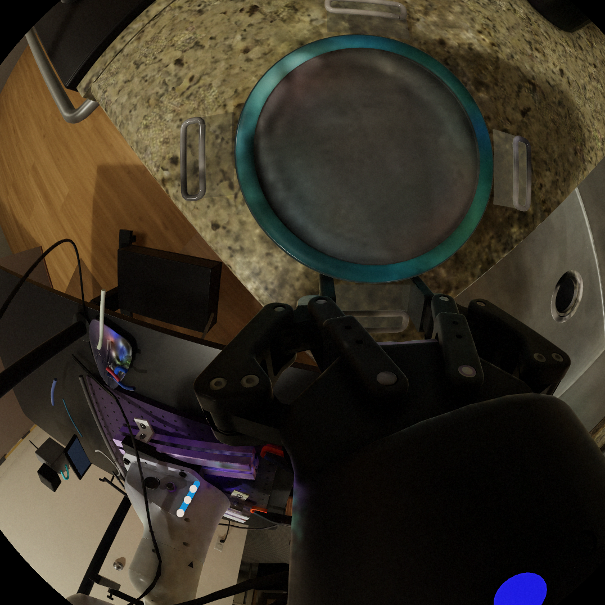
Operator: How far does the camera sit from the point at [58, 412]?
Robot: 19.5 inches
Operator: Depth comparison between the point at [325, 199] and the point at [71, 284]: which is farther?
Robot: the point at [71, 284]
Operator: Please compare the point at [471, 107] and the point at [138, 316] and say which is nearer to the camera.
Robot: the point at [471, 107]
